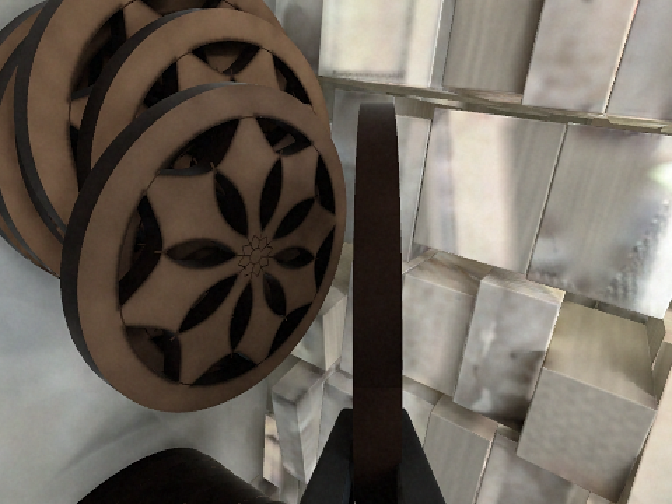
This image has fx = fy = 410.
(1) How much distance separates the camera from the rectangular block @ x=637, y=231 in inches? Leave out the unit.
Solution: 6.8
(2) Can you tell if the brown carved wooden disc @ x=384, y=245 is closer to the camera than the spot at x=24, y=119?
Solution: Yes
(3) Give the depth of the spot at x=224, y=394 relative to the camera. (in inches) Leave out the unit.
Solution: 7.3
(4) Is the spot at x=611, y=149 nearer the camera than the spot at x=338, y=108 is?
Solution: Yes
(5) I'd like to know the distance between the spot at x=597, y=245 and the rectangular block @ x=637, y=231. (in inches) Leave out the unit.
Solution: 0.7
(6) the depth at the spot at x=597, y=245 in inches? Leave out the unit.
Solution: 7.2
